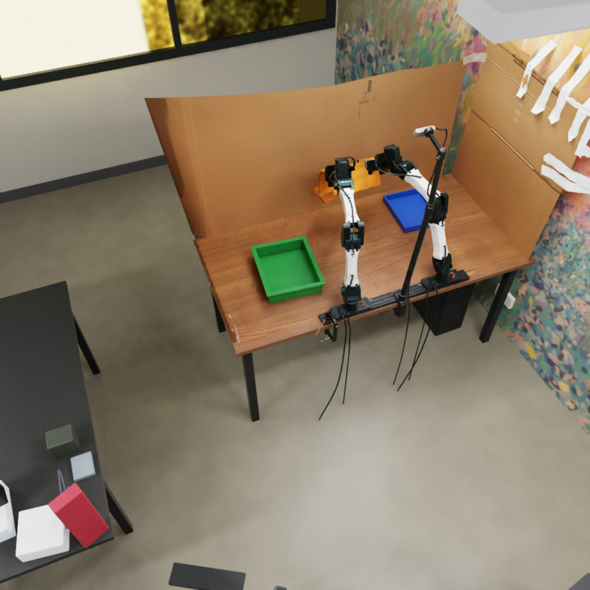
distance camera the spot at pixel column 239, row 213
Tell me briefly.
Around 3.0 meters.
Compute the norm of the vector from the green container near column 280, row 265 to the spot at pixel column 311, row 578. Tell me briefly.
Just about 1.5 meters.
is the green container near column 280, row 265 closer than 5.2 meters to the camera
yes
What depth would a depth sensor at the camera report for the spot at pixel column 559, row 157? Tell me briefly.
Somewhere near 2.6 meters.
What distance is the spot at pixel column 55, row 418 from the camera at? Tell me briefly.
Around 2.4 meters.
